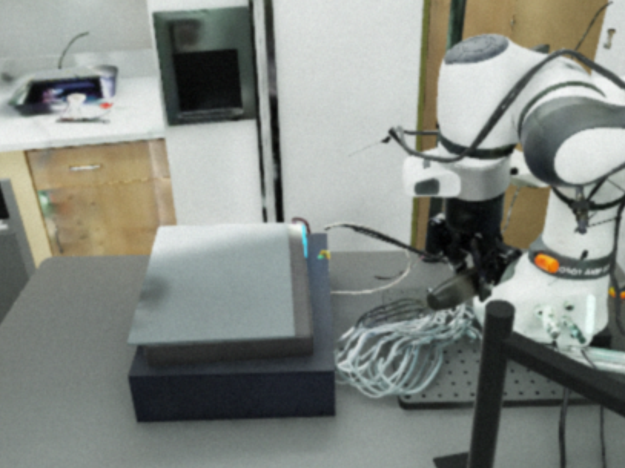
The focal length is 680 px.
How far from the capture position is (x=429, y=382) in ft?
3.470

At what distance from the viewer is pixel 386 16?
83.02 inches

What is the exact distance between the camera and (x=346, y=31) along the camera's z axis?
6.929ft

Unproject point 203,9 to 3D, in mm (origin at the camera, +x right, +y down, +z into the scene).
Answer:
(-320, -659, 1998)

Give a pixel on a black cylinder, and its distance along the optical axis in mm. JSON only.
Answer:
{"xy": [461, 290], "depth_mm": 894}

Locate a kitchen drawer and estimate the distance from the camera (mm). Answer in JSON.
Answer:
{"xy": [94, 158], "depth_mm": 2328}

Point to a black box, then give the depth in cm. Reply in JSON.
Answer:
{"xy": [217, 398], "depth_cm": 101.1}

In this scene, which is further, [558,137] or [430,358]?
[430,358]

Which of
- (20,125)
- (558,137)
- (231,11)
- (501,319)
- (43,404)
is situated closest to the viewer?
(558,137)

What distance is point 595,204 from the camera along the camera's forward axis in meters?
0.975

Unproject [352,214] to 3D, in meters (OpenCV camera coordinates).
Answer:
(0.145, -0.072, 2.450)

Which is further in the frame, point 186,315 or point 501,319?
point 186,315

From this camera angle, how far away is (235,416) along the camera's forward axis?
1030mm

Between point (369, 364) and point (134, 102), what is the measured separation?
1795 millimetres

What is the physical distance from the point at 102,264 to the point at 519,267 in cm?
83.9

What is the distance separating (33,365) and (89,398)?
0.464 ft

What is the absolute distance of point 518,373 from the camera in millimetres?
1082

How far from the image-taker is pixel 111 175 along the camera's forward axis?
2.369 metres

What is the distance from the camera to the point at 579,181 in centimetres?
68.4

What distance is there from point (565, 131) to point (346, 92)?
1.606 meters
